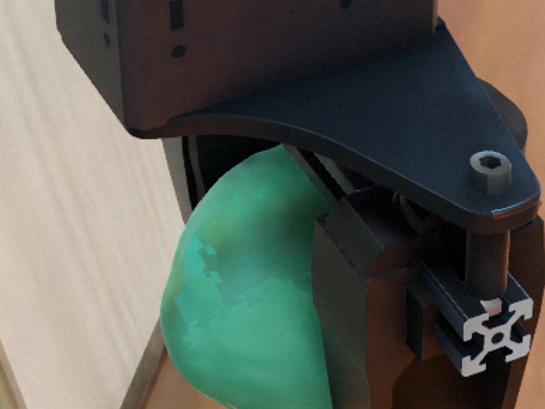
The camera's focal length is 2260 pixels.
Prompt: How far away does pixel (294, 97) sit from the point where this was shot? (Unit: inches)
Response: 11.6 inches

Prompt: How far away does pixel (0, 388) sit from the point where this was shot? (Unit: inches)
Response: 14.8 inches

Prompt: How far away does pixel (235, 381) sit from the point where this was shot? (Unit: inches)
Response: 13.1 inches

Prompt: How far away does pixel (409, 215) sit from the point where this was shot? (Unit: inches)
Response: 11.5 inches

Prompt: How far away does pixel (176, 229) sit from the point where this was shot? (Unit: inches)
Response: 17.6 inches

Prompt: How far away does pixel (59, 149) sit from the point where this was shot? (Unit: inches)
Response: 15.7 inches

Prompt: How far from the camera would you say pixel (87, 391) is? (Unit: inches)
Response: 15.9 inches

